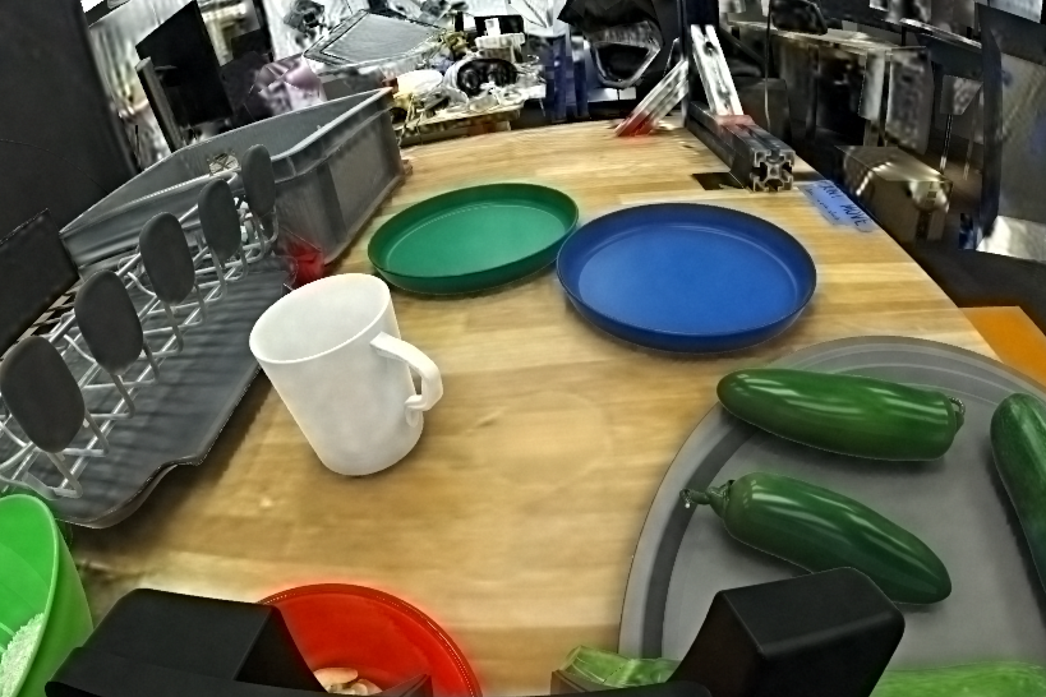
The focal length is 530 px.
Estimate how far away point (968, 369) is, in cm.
22.5
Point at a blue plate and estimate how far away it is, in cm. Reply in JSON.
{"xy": [683, 290], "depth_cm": 34.4}
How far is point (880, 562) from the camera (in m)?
0.15
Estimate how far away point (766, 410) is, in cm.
21.7
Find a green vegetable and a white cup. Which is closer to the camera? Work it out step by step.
Green vegetable: pixel (1044, 487), depth ≈ 13.6 cm
White cup: pixel (319, 373), depth ≈ 22.0 cm
Compare the depths: 13.6 < 22.0
Closer to the camera: green vegetable
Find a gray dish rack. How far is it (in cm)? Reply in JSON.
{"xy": [61, 442], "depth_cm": 19.7}
